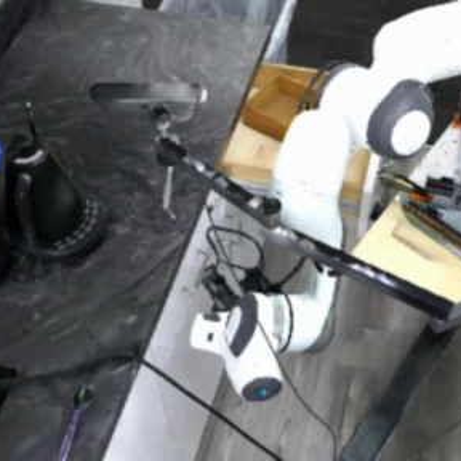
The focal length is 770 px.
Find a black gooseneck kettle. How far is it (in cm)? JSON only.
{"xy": [31, 205], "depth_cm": 138.0}
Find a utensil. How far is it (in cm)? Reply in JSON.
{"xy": [88, 388], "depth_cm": 126.2}
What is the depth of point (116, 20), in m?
1.95
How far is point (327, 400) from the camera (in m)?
2.20
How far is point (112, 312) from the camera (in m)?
1.37
